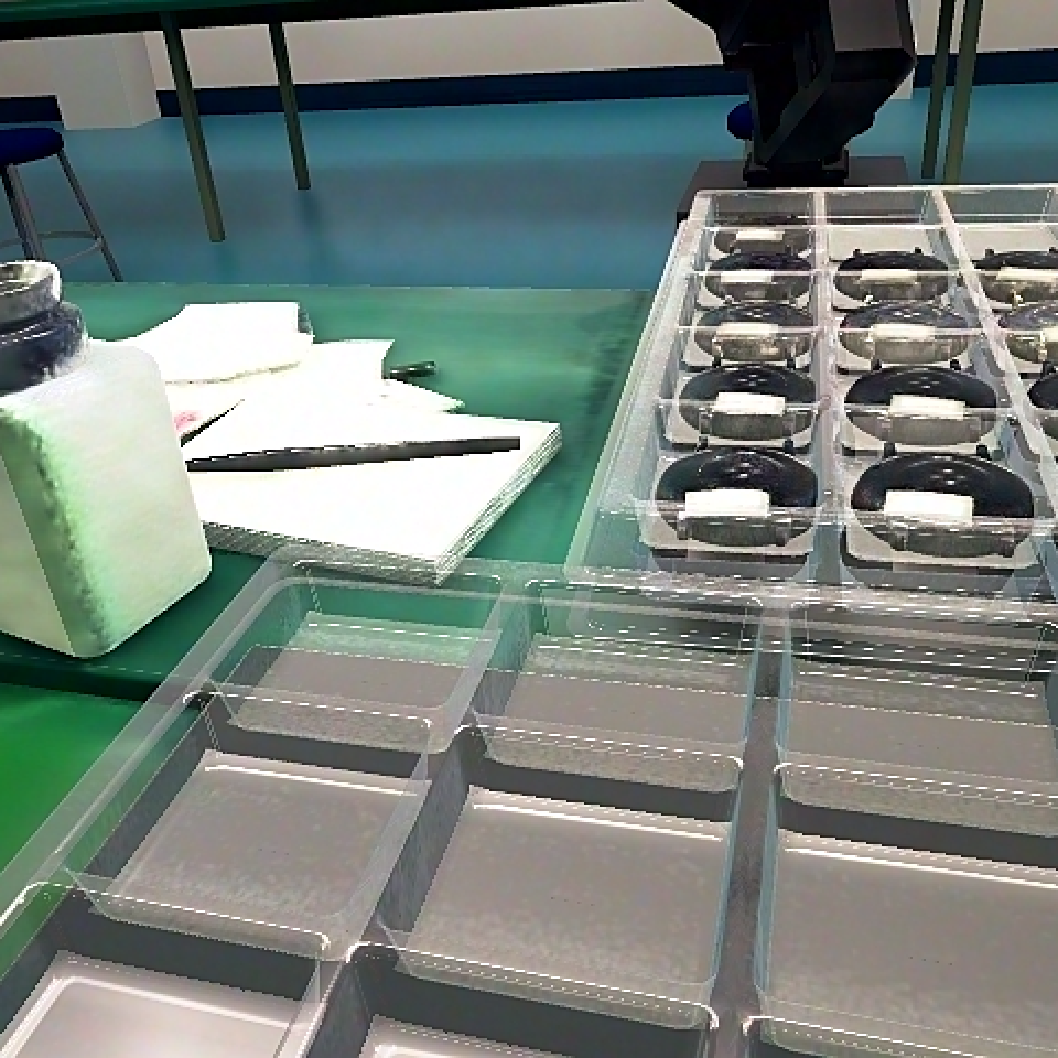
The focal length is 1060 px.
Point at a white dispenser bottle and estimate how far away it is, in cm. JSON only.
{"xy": [51, 463], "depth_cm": 26.8}
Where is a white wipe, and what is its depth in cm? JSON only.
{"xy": [192, 333], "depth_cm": 50.6}
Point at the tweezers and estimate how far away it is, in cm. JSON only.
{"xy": [474, 446], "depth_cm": 36.3}
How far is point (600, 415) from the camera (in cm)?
40.9
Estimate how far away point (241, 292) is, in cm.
58.1
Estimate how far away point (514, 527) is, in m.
0.341
